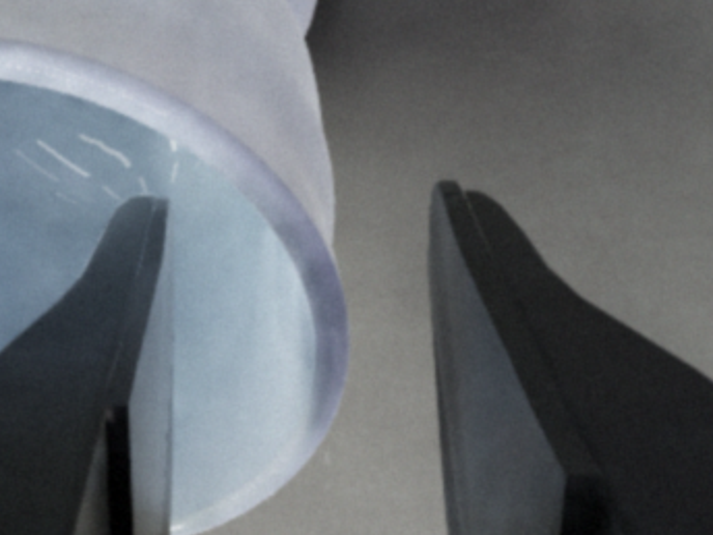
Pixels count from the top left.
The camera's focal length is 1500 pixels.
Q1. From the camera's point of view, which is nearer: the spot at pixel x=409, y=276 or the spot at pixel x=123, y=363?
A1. the spot at pixel x=123, y=363

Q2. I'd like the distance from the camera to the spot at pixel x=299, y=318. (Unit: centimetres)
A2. around 19 cm

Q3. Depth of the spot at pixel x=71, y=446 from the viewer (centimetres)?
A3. around 13 cm

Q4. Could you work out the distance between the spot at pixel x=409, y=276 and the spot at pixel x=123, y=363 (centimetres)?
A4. around 17 cm

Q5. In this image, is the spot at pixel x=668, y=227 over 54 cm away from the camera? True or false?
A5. false

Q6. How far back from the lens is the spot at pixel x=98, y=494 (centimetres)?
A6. around 13 cm

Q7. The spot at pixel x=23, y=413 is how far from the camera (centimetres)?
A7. around 13 cm

